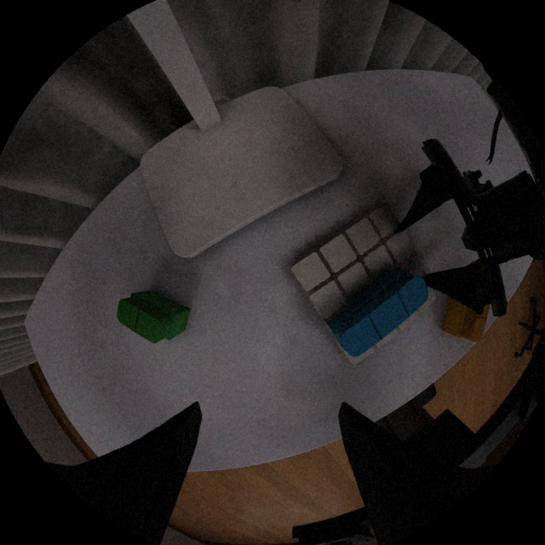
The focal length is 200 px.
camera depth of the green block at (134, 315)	16.4 centimeters
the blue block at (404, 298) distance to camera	14.6 centimeters
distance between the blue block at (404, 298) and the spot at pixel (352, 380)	12.9 centimeters
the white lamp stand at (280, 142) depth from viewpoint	19.1 centimeters
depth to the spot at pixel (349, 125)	20.3 centimeters
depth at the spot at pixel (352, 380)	21.2 centimeters
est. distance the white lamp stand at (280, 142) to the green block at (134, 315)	23.3 centimeters
